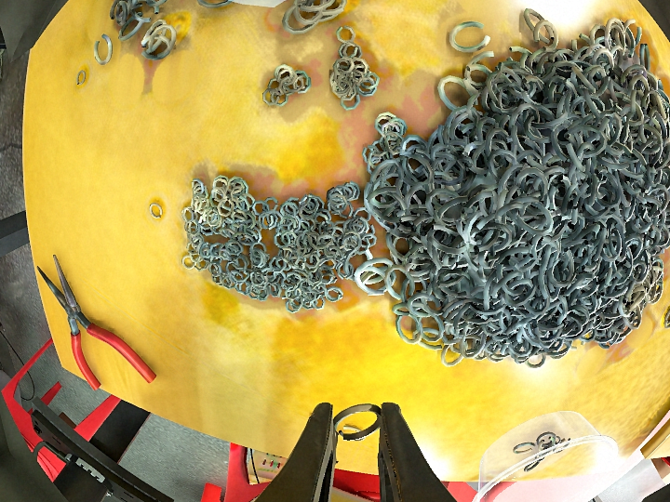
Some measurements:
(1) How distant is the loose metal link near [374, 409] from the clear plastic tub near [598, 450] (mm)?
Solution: 233 millimetres
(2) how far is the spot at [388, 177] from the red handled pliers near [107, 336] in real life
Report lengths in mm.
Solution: 213 millimetres
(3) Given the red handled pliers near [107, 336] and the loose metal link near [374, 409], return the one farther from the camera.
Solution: the red handled pliers
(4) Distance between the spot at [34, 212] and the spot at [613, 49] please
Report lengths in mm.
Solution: 365 millimetres
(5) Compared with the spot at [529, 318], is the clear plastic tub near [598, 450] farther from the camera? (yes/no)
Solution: yes
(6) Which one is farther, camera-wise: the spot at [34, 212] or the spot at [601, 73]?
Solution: the spot at [34, 212]
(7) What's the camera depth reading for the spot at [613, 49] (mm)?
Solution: 95 millimetres
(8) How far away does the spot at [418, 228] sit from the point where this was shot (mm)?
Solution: 139 millimetres
